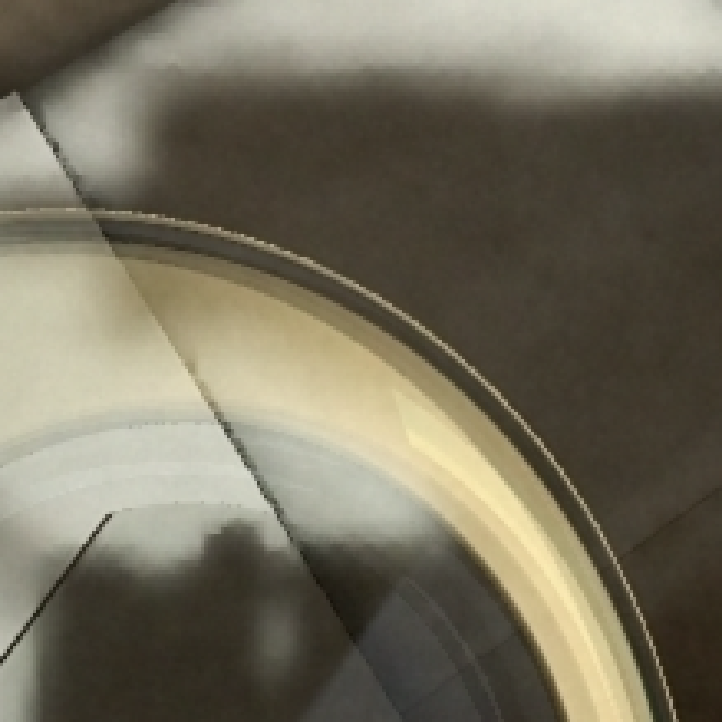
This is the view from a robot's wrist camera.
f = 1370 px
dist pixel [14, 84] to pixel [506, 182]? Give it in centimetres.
9.6 centimetres
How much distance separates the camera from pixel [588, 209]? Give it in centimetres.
23.9 centimetres
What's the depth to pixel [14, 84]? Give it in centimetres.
26.2 centimetres
